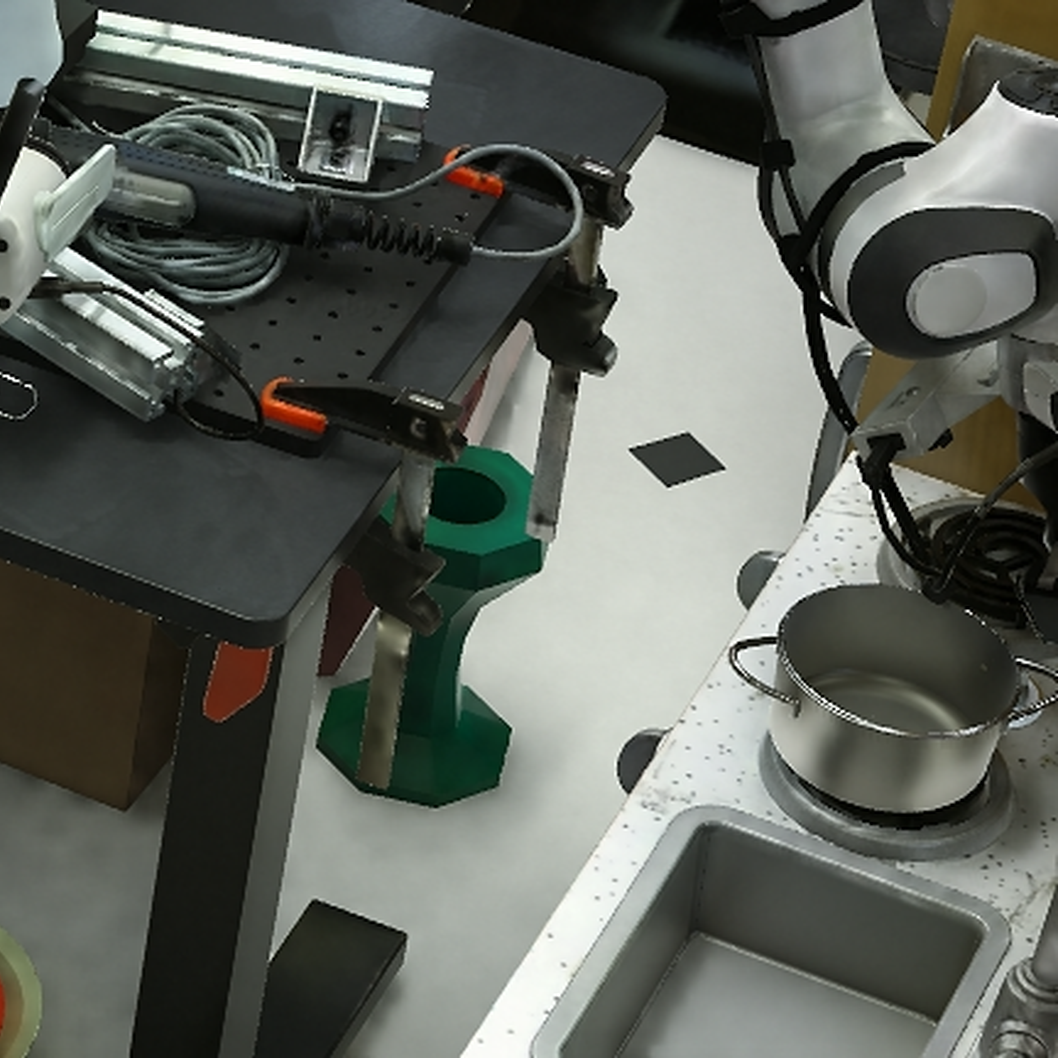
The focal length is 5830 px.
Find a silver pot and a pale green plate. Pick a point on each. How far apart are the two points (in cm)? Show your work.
Silver pot: at (851, 677), depth ≈ 312.4 cm
Pale green plate: at (28, 1007), depth ≈ 365.4 cm
Difference in the image plane ≈ 50.0 cm
Depth difference = 365.4 − 312.4 = 53.0 cm
Straight-line distance = √(difference in the image plane² + depth difference²) = √(50.0² + 53.0²) = 72.9 cm
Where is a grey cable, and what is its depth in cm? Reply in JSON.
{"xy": [182, 133], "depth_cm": 320.4}
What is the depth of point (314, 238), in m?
3.11
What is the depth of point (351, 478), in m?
3.02
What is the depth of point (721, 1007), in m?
3.03
